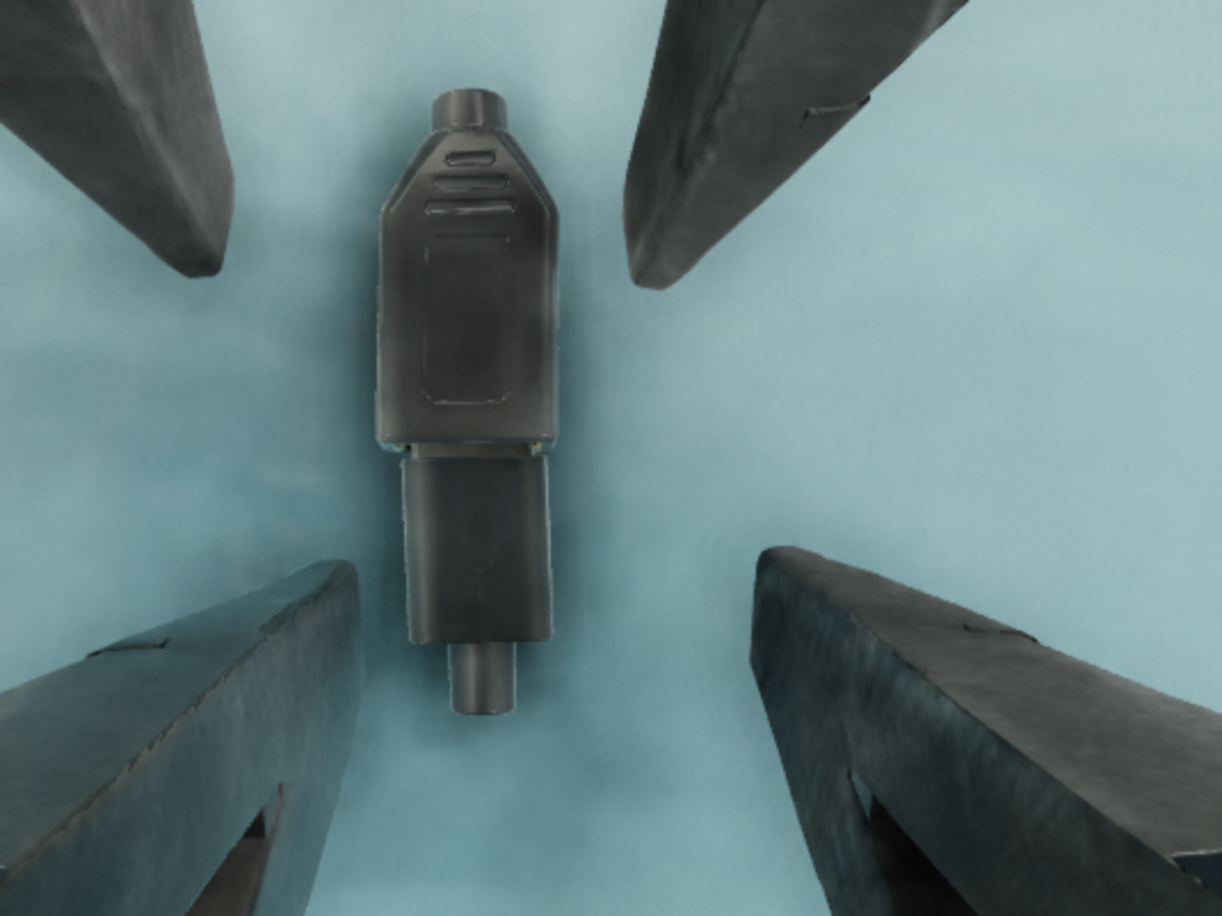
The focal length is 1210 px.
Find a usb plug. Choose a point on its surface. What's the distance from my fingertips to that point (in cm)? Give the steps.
Where the fingertips would meet: at (552, 656), depth ≈ 10.3 cm
Usb plug: at (476, 505), depth ≈ 11.7 cm
Forward = object depth - fingertip depth = 11.7 - 10.3 = 1.4 cm
Right of the fingertips ≈ -0.7 cm
Down from the fingertips ≈ -1.3 cm
Distance = √(forward² + right² + down²) = √(1.4² + (-0.7)² + (-1.3)²) = 2.0 cm
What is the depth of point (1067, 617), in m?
0.125
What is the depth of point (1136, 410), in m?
0.127
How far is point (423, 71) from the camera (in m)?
0.127
